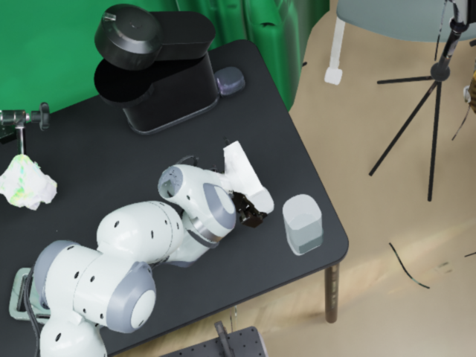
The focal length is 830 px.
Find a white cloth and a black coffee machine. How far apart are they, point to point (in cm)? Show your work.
White cloth: at (27, 184), depth ≈ 198.9 cm
Black coffee machine: at (175, 86), depth ≈ 206.3 cm
Difference in the image plane ≈ 42.7 cm
Depth difference = 206.3 − 198.9 = 7.4 cm
Distance = √(difference in the image plane² + depth difference²) = √(42.7² + 7.4²) = 43.3 cm
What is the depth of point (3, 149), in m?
2.246
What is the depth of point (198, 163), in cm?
216.8
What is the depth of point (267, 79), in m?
2.243
